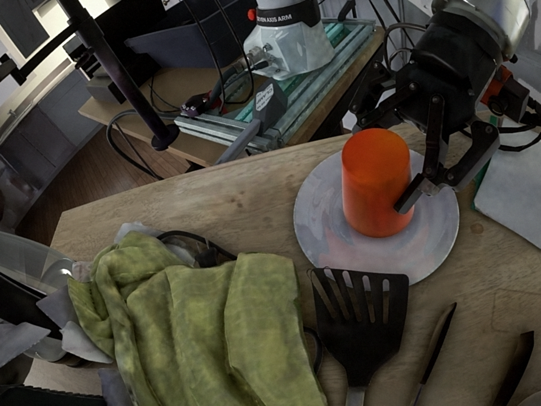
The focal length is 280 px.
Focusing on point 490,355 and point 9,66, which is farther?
point 9,66

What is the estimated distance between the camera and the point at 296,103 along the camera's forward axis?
47.4 cm

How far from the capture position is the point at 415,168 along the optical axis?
277 millimetres

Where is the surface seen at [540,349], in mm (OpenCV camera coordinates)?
(247, 134, 142)

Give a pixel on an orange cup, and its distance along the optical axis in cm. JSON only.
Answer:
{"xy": [374, 180], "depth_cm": 19.6}

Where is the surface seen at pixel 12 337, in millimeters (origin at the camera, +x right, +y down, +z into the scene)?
(-195, 101, 128)

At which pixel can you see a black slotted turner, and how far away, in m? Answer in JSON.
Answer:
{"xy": [349, 349], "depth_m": 0.208}

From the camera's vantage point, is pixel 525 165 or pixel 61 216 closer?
pixel 525 165

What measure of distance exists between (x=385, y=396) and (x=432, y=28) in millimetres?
308

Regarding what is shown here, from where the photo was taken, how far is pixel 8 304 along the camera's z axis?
0.486ft

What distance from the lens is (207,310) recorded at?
0.750 feet

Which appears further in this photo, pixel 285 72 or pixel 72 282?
pixel 285 72

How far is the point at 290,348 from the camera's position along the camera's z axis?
0.685 ft

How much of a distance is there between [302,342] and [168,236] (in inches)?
8.23

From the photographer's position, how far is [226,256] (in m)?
0.294

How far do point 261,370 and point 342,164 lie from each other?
174 millimetres

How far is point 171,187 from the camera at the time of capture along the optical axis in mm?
406

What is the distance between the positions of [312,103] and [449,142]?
275 mm

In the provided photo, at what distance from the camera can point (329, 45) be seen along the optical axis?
1.633 ft
